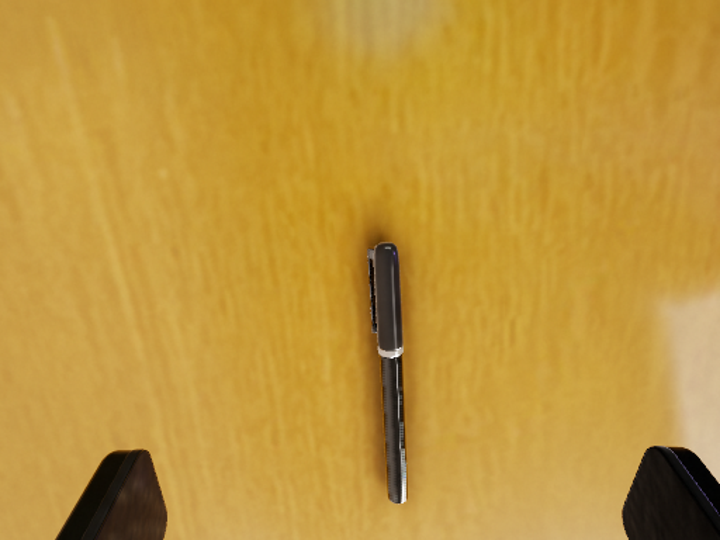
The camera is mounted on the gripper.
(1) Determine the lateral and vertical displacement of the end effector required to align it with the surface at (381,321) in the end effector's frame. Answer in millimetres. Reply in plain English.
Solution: To line the gripper up with the surface at (381,321) in its own frame, it should move 3 mm to the right and 43 mm down.
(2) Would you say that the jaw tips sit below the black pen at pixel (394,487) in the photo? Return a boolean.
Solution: False.
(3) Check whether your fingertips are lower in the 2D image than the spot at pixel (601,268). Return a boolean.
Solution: True.
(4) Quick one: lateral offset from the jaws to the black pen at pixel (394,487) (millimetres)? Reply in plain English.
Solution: Compared with the fingertips, the black pen at pixel (394,487) sits off to the side by 11 mm to the right.
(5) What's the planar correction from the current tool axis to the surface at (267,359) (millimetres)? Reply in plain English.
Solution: To line the gripper up with the surface at (267,359) in its own frame, it should move 51 mm to the left and 69 mm down.
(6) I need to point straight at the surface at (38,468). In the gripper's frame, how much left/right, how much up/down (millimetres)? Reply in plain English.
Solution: The sideways and vertical offset from the gripper's axis to the surface at (38,468) is 174 mm to the left and 131 mm down.
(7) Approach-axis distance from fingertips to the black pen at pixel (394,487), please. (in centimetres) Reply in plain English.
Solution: Projected onto the approach axis, the distance from the fingertips to the black pen at pixel (394,487) comes to 8.8 cm.
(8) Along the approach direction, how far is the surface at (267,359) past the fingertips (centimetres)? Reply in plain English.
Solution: Moving straight along its axis, the tool tip reaches the level of the surface at (267,359) after 10.9 cm.
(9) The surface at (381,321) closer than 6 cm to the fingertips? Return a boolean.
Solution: False
